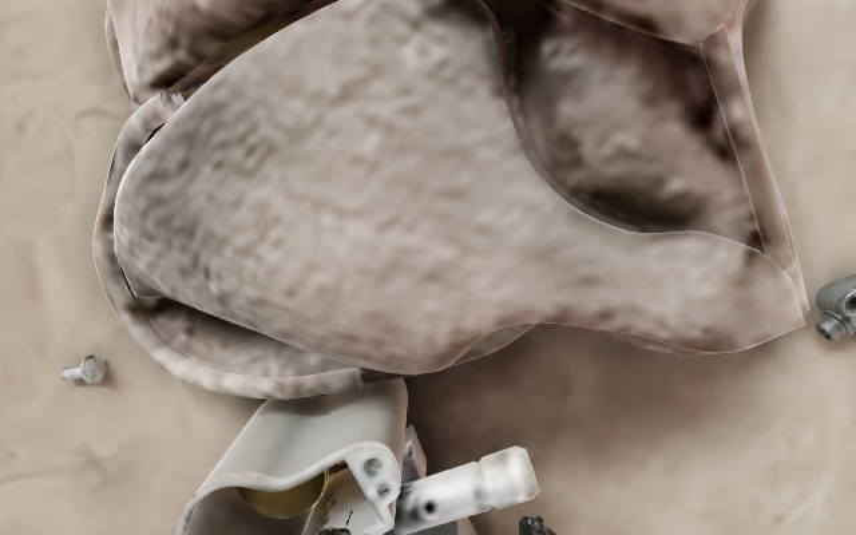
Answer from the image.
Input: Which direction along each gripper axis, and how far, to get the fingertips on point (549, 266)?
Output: Right 20 mm, up 38 mm and forward 28 mm.
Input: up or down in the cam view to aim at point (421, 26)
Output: Up.
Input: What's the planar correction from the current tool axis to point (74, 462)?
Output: Left 101 mm and down 35 mm.
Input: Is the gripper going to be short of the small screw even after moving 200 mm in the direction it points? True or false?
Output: False.
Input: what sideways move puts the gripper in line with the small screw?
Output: Left 90 mm.
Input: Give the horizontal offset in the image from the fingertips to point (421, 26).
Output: Left 2 mm.
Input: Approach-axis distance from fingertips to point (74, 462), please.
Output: 70 mm.
